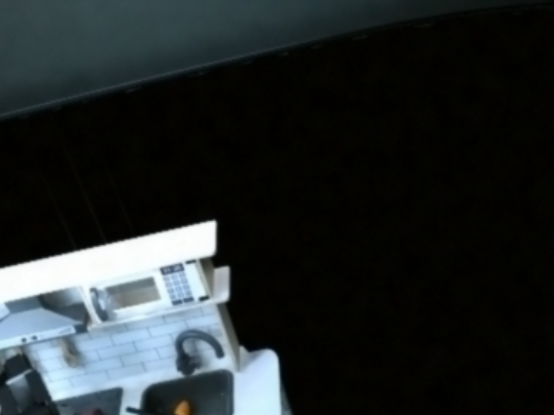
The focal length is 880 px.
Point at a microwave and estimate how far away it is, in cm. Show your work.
Pixel: (176, 278)
Edge pixels: (90, 304), (201, 279)
Span in pixels = √((201 - 90)² + (304 - 279)²) = 114 px
Physical span ≈ 25.8 cm
Depth = focal length × physical span / span in pixels = 880 × 25.8 / 114 = 199.2 cm
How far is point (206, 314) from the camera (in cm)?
220.1
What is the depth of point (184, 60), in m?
3.181
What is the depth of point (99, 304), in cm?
201.6
